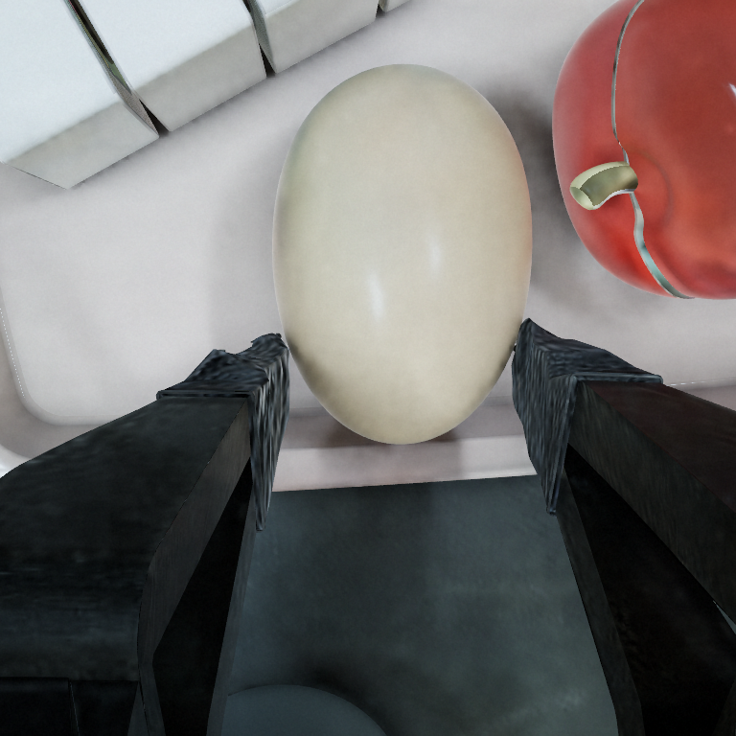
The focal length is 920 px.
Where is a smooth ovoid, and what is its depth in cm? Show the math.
Position in the image: (385, 349)
Edges: (402, 64), (402, 444)
Apparent span = 444 - 64 = 380 px
True span: about 5.8 cm
Distance = focal length * true span / apparent span = 920 * 5.8 / 380 = 14.0 cm
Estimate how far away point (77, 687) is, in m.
0.07
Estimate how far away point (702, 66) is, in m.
0.13
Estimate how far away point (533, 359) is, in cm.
13.8
